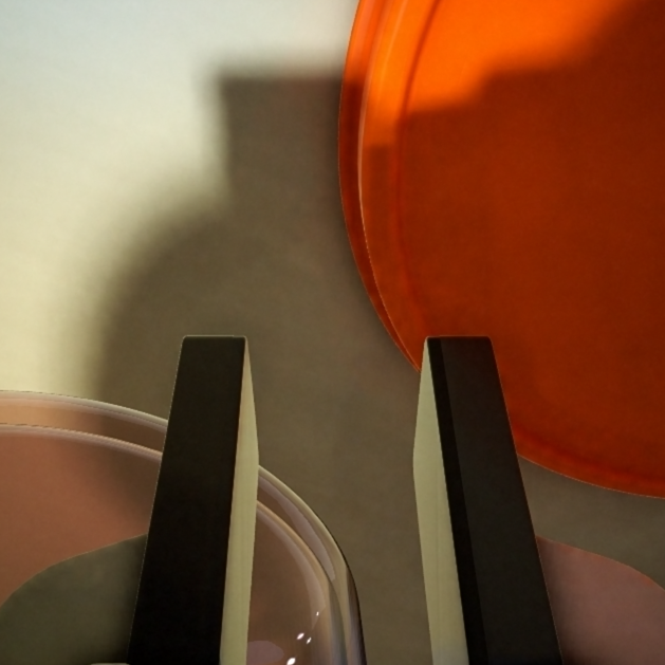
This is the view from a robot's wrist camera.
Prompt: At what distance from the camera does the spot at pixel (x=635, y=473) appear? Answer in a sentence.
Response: In this image, the depth of the spot at pixel (x=635, y=473) is roughly 160 mm.

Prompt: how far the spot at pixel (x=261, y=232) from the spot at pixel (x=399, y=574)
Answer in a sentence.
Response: The segment joining the spot at pixel (x=261, y=232) and the spot at pixel (x=399, y=574) has a length of 104 mm.

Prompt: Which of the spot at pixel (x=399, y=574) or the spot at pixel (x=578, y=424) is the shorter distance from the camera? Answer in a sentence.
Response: Between the spot at pixel (x=399, y=574) and the spot at pixel (x=578, y=424), the one that comes first in depth is the spot at pixel (x=578, y=424).

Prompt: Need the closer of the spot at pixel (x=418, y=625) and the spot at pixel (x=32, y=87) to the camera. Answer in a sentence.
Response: Of the two, the spot at pixel (x=418, y=625) and the spot at pixel (x=32, y=87), the one nearest the camera is the spot at pixel (x=32, y=87).

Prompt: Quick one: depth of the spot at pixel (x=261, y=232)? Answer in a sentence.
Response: The spot at pixel (x=261, y=232) has a depth from the camera of 132 mm.

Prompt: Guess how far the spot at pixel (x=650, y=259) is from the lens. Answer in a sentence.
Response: The spot at pixel (x=650, y=259) has a depth from the camera of 128 mm.

